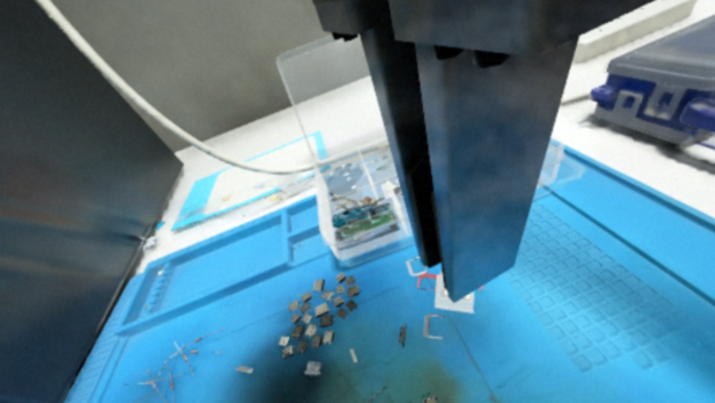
What's the additional depth of the blue edged rectangular sheet located at [212, 191] compared with the white cable located at [53, 12]? A rough figure will do.
16 centimeters.
Need the farther of the surface at [69, 72] and the surface at [707, 261] from the camera.
The surface at [69, 72].
Tell me whether the surface at [8, 298] is closer to the camera than the surface at [79, 173]. (Y/N)
Y.
Quick one: depth of the surface at [204, 257]? A rough figure will do.
28 centimeters.
Camera-to-surface at [584, 367] range? A rough figure will do.
11 centimeters.
Work out how far the surface at [68, 80] is from the camera's viewpoint. A rough figure will do.
35 centimeters.
